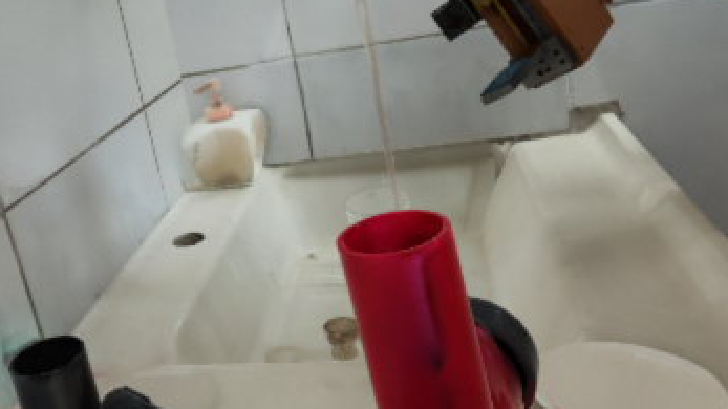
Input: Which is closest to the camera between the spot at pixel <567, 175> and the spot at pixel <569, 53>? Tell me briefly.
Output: The spot at pixel <569, 53>.
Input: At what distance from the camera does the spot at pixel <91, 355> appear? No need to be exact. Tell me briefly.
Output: Maybe 56 cm.
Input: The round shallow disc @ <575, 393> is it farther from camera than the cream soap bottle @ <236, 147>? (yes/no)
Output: No.
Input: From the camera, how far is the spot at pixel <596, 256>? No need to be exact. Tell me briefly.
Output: That's 63 cm.
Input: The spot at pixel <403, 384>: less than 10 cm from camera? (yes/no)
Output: No.
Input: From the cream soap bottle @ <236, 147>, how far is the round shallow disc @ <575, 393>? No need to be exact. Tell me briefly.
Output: approx 51 cm
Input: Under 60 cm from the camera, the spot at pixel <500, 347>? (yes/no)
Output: Yes.
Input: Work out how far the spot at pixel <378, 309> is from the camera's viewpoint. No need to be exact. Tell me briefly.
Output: Estimated at 23 cm.
